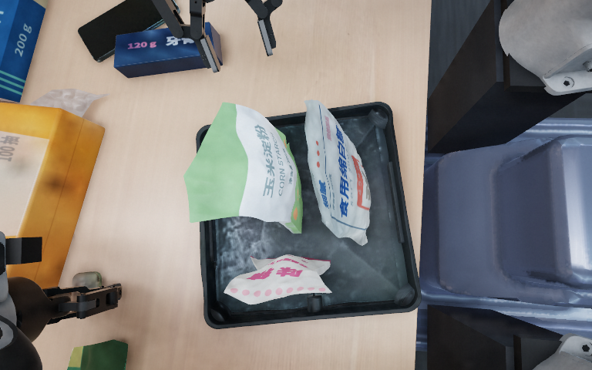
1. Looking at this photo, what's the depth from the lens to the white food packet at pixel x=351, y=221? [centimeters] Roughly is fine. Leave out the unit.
42
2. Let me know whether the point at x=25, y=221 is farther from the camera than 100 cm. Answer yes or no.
no
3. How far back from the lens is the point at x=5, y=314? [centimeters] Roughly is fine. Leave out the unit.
32
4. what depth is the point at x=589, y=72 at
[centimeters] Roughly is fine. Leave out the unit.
49
